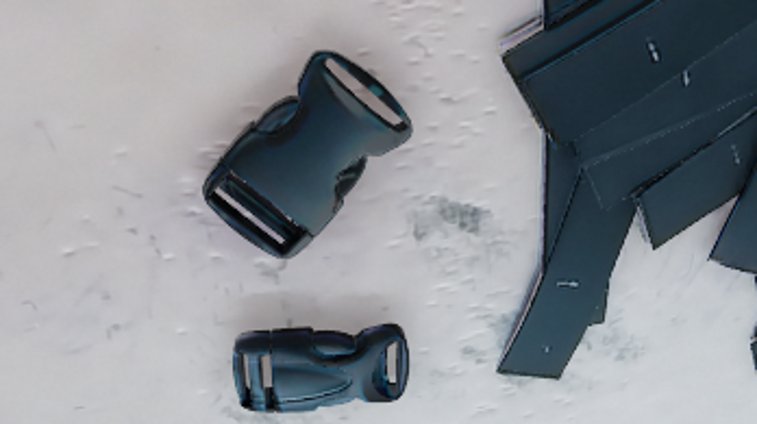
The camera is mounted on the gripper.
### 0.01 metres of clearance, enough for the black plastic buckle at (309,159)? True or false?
False.

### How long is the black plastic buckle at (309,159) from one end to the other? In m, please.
At its longest, the black plastic buckle at (309,159) measures roughly 0.047 metres.

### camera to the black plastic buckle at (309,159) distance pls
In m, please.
The distance between the lens and the black plastic buckle at (309,159) is 0.141 metres.

